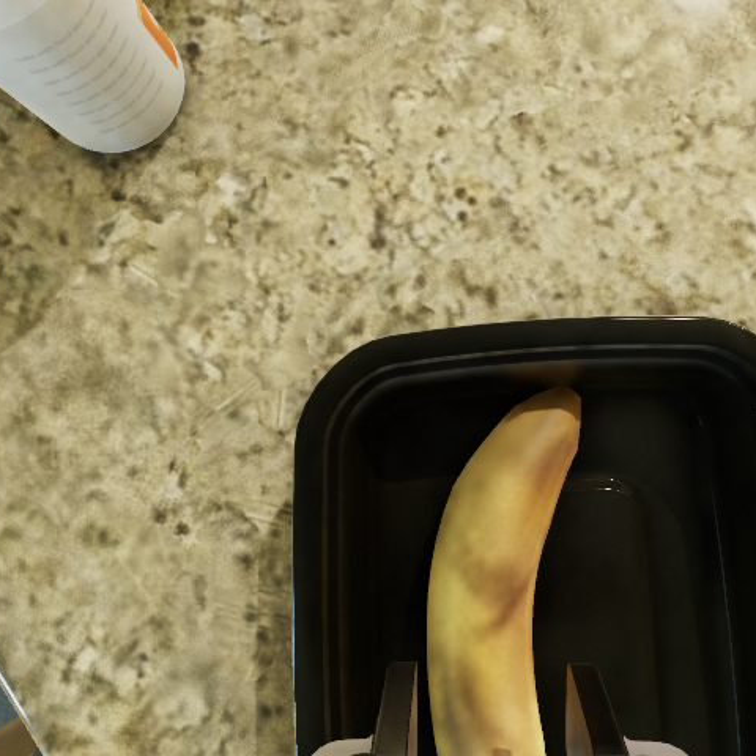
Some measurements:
Query: In this picture, point (x=185, y=523) is left of the gripper or right?
Result: Left
Query: If I want the fingers aimed exactly at the ripe banana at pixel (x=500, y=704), how do I shift them without going forward in cm? Round it. Write numbers in words.
Result: Right by zero centimetres; down by two centimetres
Query: For the fingers to point straight at point (x=52, y=581), how much horizontal and vertical travel is needed in cm? Round it. Write numbers in words.
Result: Left by fourteen centimetres; up by zero centimetres
Query: Along the gripper's forward direction, how far do the fingertips have left to point (x=52, y=581) in cm? Round it. Write numbers in words.
Result: Seven centimetres
Query: What is the separation between the fingertips and point (x=473, y=692) in cm? Round it. Write numbers in words.
Result: Three centimetres
Query: If we only count the gripper's forward direction, how far is the ripe banana from the fingertips in cm? Round it. Write numbers in words.
Result: Three centimetres
